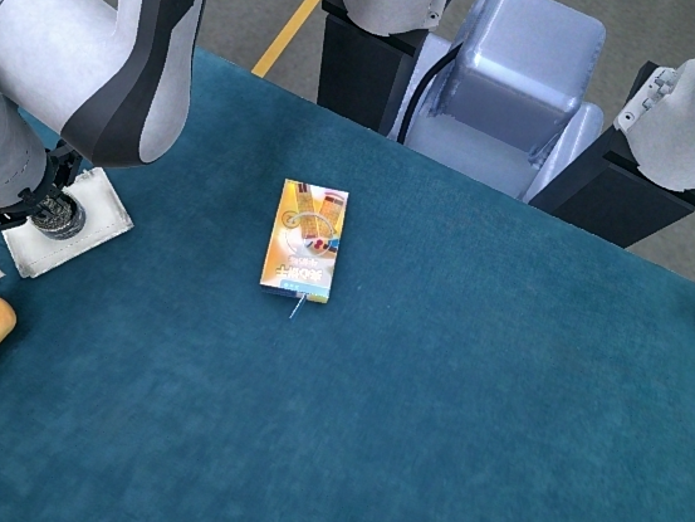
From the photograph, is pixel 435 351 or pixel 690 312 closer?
pixel 435 351

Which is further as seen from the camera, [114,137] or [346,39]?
[346,39]

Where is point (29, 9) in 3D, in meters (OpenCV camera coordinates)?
(-0.197, -0.155, 0.287)

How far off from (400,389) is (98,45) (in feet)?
1.541

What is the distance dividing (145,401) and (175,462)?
0.252 feet

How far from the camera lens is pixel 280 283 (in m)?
0.580

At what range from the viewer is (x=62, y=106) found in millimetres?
302

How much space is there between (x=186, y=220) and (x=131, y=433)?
268mm

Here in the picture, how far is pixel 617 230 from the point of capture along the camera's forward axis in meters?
0.850

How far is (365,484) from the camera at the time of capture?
0.545 m

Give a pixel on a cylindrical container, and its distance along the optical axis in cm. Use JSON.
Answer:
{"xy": [79, 223], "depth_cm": 58.1}

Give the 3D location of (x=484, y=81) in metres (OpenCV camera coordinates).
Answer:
(0.214, -0.282, 0.761)

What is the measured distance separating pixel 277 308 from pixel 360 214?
0.573 feet

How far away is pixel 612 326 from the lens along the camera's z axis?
0.653 m

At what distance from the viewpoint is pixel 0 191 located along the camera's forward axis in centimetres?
36.6

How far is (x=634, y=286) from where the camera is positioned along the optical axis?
0.678 meters

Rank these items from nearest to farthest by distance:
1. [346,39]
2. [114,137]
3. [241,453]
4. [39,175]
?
[114,137] → [39,175] → [241,453] → [346,39]

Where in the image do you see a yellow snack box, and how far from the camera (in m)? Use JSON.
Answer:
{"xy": [292, 279], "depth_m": 0.583}

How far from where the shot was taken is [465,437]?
1.898ft
